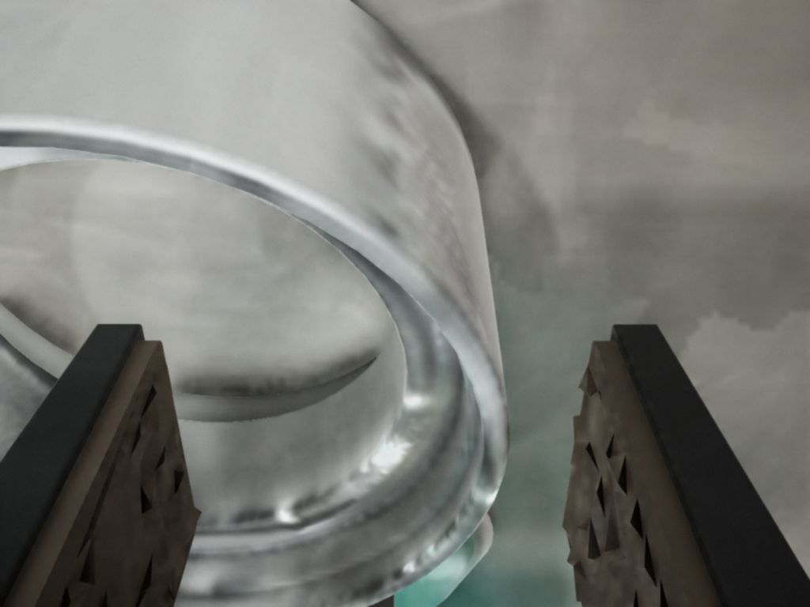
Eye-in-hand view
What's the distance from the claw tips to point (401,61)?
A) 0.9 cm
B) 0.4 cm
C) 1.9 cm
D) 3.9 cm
D
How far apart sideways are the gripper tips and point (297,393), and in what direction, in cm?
Left 1.4 cm.
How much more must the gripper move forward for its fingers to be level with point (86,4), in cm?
0.8 cm.
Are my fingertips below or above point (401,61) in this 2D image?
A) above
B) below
B
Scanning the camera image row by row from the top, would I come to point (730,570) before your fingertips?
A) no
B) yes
A
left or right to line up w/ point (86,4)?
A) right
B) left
B
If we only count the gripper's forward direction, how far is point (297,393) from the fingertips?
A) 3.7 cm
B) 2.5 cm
A
